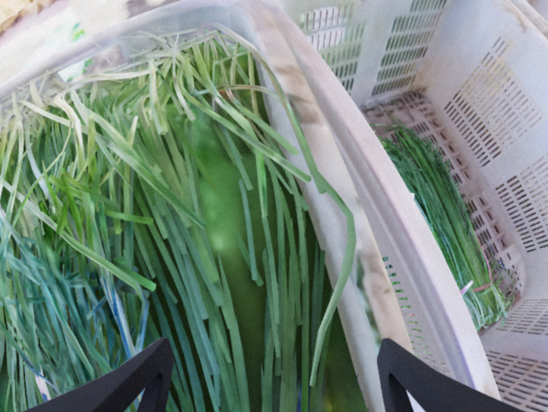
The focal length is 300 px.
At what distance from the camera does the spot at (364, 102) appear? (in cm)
roughly 67 centimetres

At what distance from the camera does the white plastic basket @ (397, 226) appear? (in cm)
roughly 23 centimetres

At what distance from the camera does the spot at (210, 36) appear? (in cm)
roughly 32 centimetres

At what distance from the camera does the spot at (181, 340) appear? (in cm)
roughly 21 centimetres

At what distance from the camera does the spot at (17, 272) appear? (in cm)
roughly 18 centimetres

